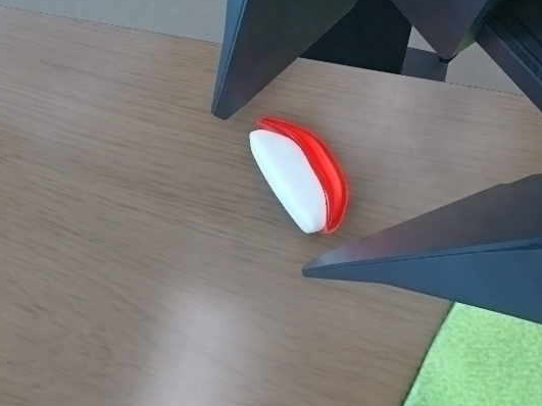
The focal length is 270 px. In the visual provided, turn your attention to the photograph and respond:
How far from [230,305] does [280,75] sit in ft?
0.440

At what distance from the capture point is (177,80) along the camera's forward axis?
157mm

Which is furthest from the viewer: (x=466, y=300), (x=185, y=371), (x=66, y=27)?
(x=66, y=27)

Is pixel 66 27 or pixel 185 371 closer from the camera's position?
pixel 185 371

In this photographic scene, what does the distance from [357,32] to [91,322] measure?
517 millimetres

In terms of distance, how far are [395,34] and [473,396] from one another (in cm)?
48.3

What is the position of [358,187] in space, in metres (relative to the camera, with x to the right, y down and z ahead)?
(0.045, -0.009, 0.153)

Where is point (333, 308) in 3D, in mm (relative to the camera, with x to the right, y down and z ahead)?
(28, 51, 143)

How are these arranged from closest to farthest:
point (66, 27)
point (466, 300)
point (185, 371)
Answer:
point (466, 300) < point (185, 371) < point (66, 27)

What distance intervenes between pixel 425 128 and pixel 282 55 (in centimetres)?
9.9

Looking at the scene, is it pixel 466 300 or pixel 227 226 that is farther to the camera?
pixel 227 226

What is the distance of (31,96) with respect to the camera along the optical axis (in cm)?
14.9

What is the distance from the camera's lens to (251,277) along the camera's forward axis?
0.468 feet

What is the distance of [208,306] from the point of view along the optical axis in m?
0.139

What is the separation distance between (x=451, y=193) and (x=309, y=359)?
0.366 ft

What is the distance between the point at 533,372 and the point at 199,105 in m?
0.207

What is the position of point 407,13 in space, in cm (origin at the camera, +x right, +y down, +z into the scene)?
(4.7, -6.7, 9.7)

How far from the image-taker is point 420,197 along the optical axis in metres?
0.154

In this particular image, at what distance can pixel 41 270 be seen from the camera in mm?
135

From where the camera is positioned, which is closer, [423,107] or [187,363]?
[187,363]

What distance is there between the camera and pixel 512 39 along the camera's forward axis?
0.080 meters

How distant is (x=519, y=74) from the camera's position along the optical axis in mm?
84

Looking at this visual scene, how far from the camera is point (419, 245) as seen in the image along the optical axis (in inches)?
2.72
